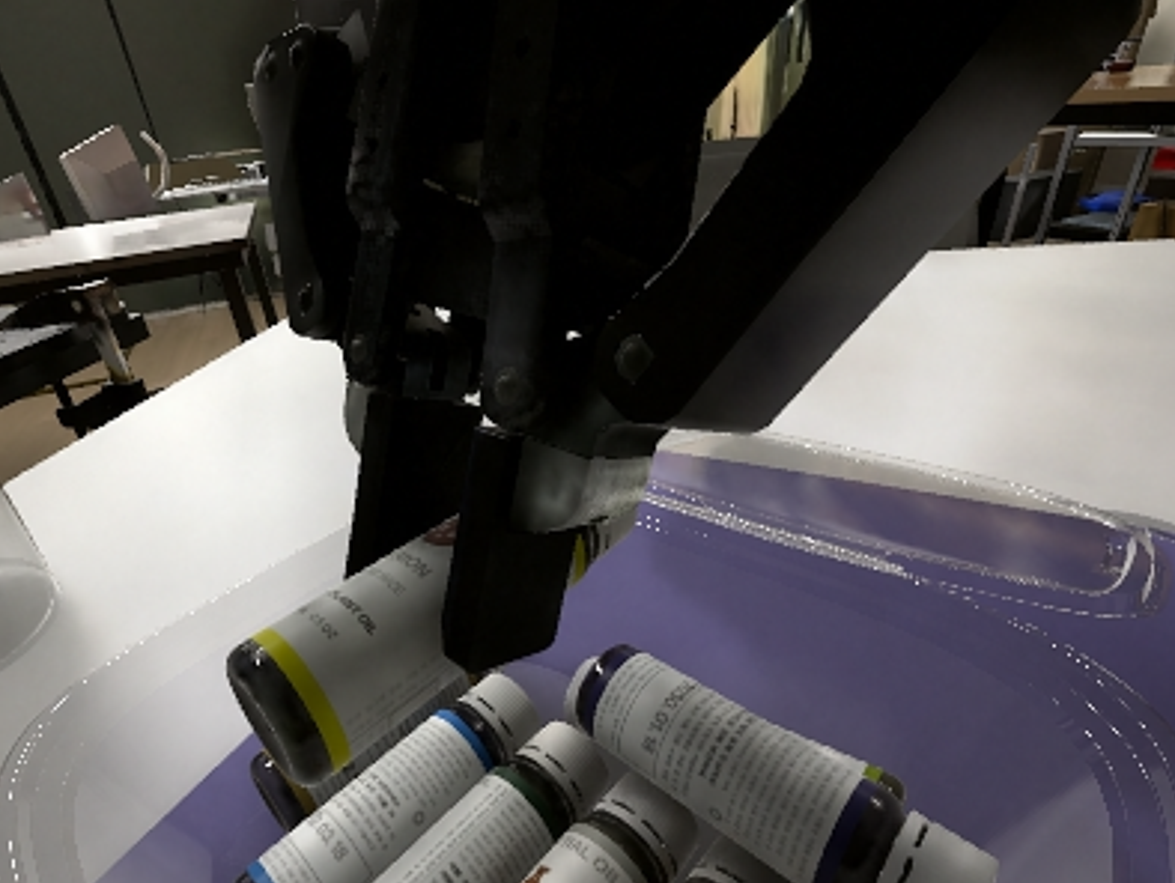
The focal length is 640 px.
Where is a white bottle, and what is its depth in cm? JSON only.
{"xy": [296, 708], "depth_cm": 8.5}
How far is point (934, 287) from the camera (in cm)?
51.7
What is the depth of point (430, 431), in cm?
11.3
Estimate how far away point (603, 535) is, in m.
0.12
